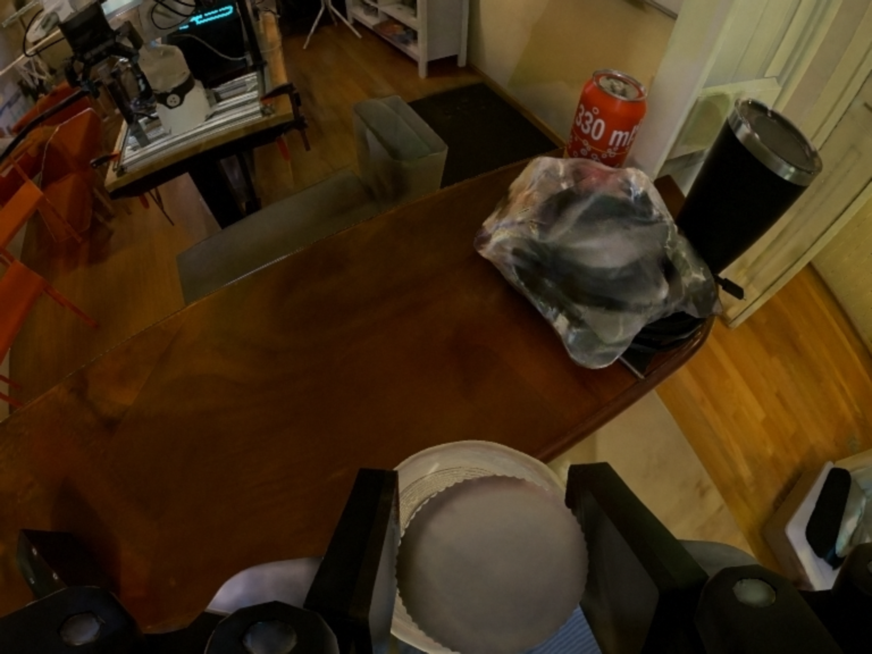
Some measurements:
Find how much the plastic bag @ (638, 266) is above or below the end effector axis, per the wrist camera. up by 2.2 inches
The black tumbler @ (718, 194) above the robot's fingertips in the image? yes
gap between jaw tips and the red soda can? 14.2 inches
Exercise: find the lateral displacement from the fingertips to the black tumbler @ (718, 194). right by 8.7 inches
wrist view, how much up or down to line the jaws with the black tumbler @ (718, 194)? up by 4.7 inches
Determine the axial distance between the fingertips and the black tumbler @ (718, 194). 8.6 inches
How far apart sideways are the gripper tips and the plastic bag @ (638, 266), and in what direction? right by 5.4 inches
